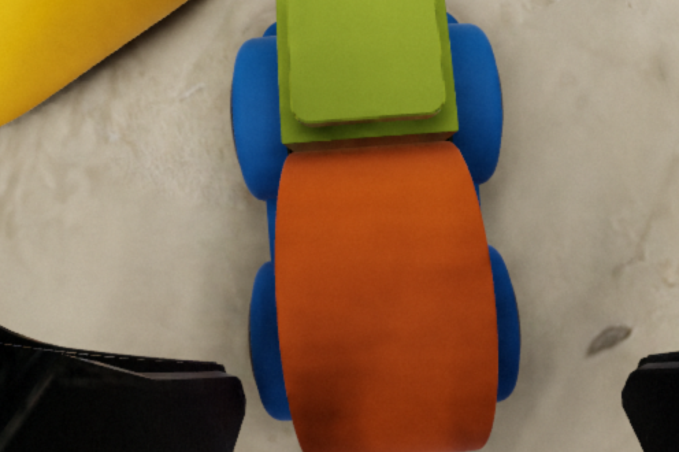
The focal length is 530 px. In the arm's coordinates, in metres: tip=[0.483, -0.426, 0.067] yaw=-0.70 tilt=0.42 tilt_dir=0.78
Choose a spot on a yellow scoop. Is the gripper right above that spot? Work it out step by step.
Yellow scoop: pixel (63, 0)
Where the gripper would land: (432, 351)
Error right in the picture ≈ -0.083 m
Error up in the picture ≈ 0.077 m
Picture right, in the arm's axes = (cos(yaw), sin(yaw)) = (cos(-0.70), sin(-0.70)) = (0.765, -0.644)
Picture up, in the arm's axes = (-sin(yaw), cos(yaw)) = (0.644, 0.765)
Move = error right × picture right + error up × picture up = -0.083 × (0.765, -0.644) + 0.077 × (0.644, 0.765) = (-0.014, 0.112) m
Goal = tip + move = (0.483, -0.426) + (-0.014, 0.112) = (0.469, -0.314) m
Distance to move = √((-0.014)² + 0.112²) = 0.113 m
Lined up (within 0.02 m)? 0.113 ≥ 0.02, so no
